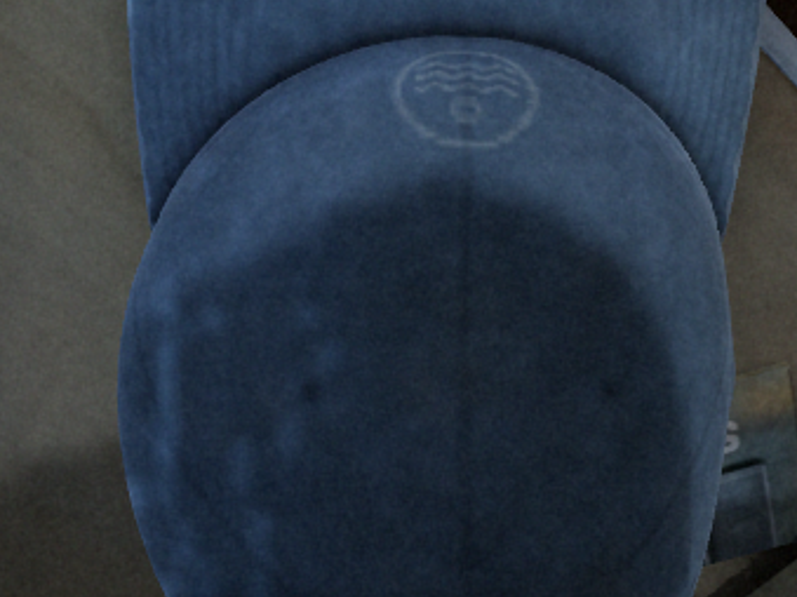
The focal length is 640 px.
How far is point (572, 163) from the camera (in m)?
0.116
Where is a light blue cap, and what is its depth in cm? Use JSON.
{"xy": [464, 128], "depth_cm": 11.6}
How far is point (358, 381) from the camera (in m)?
0.102
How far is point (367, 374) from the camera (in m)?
0.102
